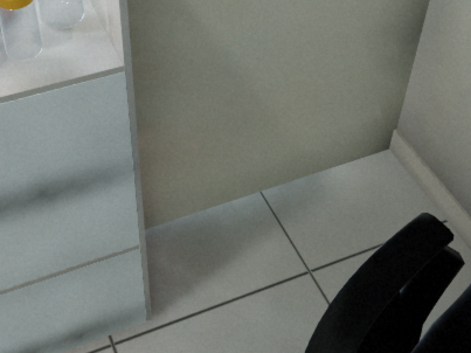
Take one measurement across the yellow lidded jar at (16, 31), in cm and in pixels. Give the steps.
Physical size ≈ 6.7 cm
Opposite edges: (2, 34), (39, 27)
Size in pixels = sqrt((39 - 2)^2 + (34 - 27)^2) = 38 px
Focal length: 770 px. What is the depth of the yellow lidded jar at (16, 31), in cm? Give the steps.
Depth = focal length * physical size / size in pixels = 770 * 6.7 / 38 = 135.8 cm
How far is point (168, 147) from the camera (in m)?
2.03
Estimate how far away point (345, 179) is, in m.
2.38
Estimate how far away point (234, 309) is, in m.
2.04
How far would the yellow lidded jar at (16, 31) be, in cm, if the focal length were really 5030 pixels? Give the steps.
Depth = focal length * physical size / size in pixels = 5030 * 6.7 / 38 = 886.9 cm
